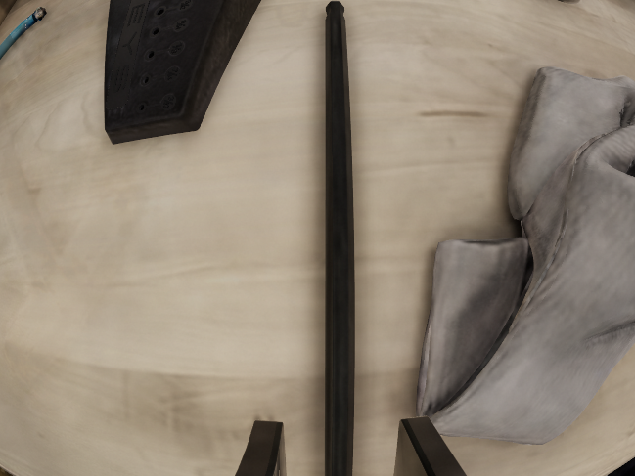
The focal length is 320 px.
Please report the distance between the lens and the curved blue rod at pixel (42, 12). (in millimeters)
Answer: Approx. 185 mm
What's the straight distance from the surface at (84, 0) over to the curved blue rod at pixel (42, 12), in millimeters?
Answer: Approx. 63 mm
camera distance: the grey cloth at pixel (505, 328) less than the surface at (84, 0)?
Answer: Yes
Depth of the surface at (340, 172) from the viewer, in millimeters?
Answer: Approx. 130 mm
